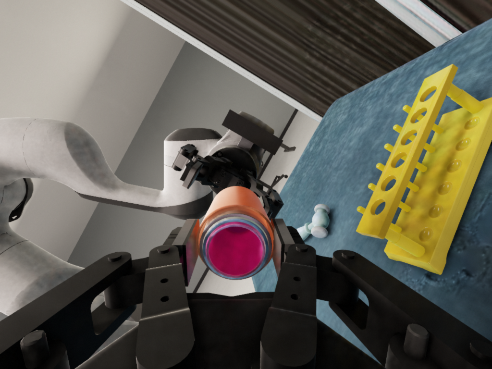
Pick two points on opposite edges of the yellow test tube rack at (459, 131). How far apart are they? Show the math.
Actual size ≈ 23.3 cm
Opposite edges: (392, 259), (457, 87)
Apparent size = sqrt((457 - 392)^2 + (259 - 87)^2) = 184 px
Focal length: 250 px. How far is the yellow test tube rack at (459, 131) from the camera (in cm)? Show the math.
Distance from the camera = focal length * actual size / apparent size = 250 * 23.3 / 184 = 31.7 cm
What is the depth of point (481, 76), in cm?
36.2
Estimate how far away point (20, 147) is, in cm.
39.9
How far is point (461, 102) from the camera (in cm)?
31.5
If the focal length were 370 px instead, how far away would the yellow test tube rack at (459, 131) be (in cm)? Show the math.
Distance from the camera = focal length * actual size / apparent size = 370 * 23.3 / 184 = 46.9 cm
